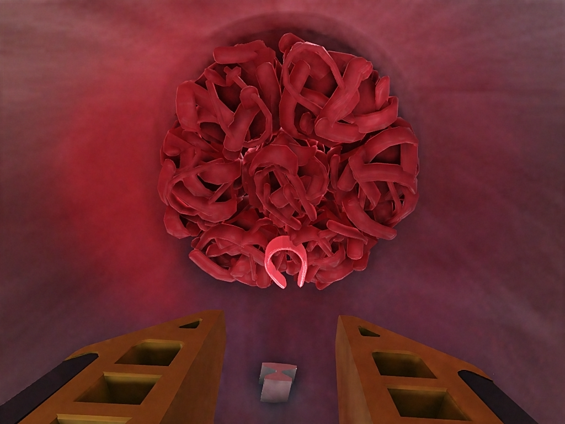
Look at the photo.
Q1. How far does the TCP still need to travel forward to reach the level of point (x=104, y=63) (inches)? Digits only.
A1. 1.9

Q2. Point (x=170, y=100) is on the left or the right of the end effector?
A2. left

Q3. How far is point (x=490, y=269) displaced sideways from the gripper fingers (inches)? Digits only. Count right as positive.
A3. 3.1

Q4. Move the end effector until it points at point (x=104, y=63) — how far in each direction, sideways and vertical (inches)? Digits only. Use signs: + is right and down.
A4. [-2.6, -2.8]

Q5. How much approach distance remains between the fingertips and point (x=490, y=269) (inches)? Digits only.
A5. 1.3

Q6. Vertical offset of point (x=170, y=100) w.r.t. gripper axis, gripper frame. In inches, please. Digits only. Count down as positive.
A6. -2.0

